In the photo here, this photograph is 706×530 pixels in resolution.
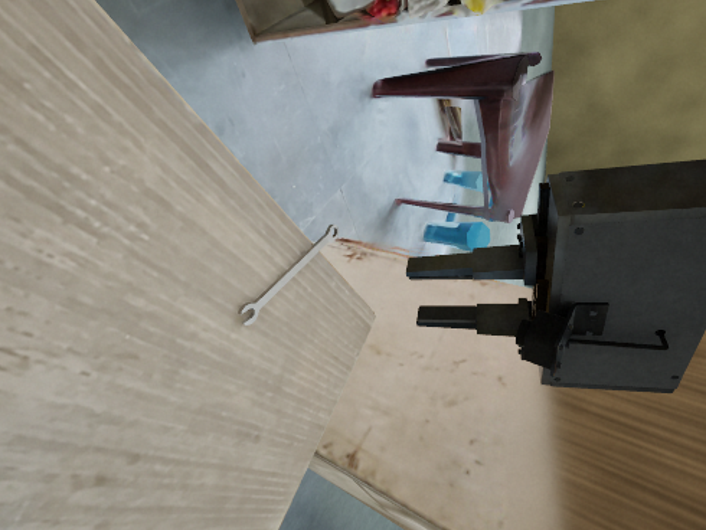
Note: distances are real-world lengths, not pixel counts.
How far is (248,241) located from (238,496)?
0.22 m

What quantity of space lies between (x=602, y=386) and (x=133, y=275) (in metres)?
0.31

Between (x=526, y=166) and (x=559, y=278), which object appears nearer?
(x=559, y=278)

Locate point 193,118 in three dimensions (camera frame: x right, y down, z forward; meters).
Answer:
(-0.095, -0.088, 0.241)

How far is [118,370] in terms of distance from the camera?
0.24m

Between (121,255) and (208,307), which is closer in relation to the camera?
(121,255)

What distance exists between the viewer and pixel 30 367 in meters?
0.20

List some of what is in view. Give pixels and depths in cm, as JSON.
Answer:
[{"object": "silver wrench", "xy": [286, 274], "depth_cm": 32.8}]

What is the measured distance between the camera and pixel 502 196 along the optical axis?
997mm

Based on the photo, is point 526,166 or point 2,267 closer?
point 2,267

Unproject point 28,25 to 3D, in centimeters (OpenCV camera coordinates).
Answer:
(-13.8, -10.3, 17.3)

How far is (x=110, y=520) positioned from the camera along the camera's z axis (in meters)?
0.25

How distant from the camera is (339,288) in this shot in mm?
402

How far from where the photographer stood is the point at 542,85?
3.046 feet

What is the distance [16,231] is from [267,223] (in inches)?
5.89

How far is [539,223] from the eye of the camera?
22.8 cm

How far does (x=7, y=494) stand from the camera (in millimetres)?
205

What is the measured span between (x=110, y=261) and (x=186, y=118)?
3.66 inches
